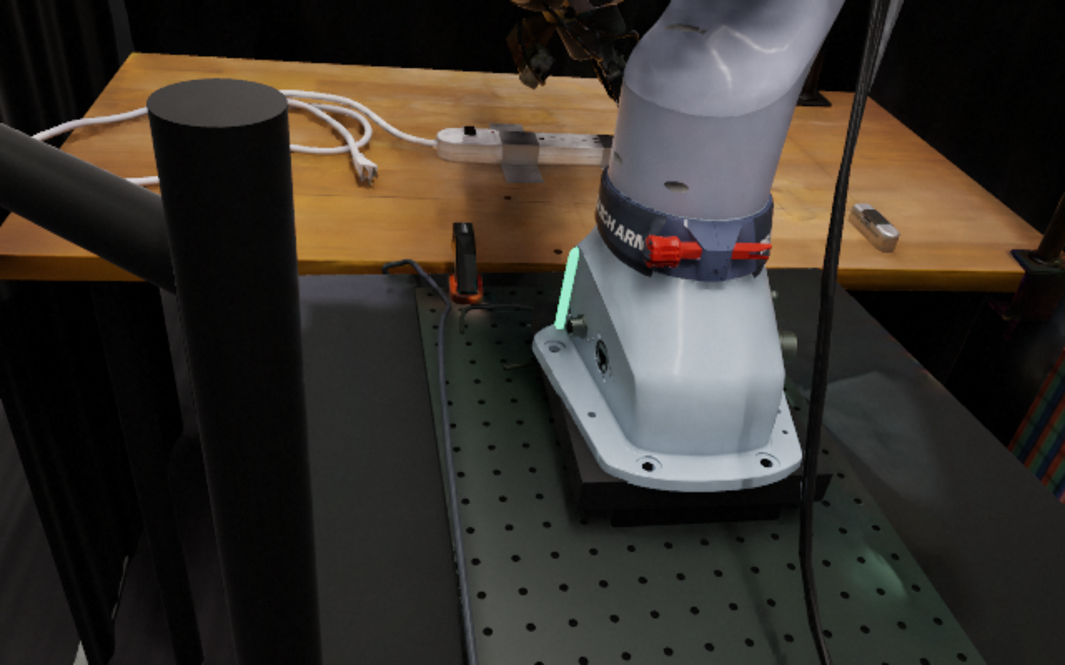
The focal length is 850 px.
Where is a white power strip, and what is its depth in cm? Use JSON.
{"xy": [450, 150], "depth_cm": 106.8}
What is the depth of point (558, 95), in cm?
132.0
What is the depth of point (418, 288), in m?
0.780
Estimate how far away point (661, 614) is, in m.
0.513
